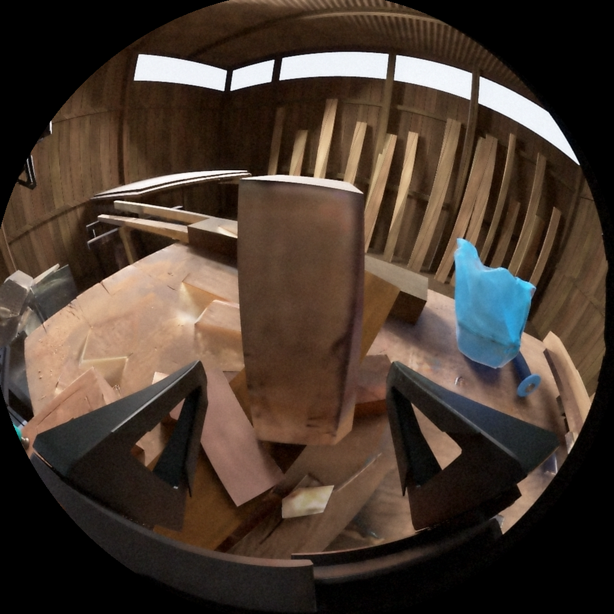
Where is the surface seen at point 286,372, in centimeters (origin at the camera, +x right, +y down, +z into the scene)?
(-0.8, 2.6, 8.5)

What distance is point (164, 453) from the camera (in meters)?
0.06

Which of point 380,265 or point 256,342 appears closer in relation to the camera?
point 256,342

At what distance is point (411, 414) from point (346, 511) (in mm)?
138

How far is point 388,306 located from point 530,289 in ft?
0.97

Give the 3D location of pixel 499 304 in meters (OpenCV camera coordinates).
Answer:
(0.330, -0.004, 0.271)

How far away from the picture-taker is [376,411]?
236 millimetres

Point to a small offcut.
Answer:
(313,502)

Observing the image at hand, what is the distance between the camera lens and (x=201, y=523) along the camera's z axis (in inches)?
3.55

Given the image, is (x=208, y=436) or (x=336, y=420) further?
(x=208, y=436)

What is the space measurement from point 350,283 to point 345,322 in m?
0.01

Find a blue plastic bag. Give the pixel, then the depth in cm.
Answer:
(485, 324), 28.5 cm

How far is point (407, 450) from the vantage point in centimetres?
7.2

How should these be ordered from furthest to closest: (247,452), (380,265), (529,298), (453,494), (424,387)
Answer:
(380,265) > (529,298) > (247,452) > (424,387) > (453,494)

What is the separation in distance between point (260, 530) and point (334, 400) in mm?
145

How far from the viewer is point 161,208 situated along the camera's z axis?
72.6cm

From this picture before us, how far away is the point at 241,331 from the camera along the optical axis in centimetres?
7.2

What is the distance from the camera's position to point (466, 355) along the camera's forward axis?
335mm

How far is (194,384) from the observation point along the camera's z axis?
0.08 meters
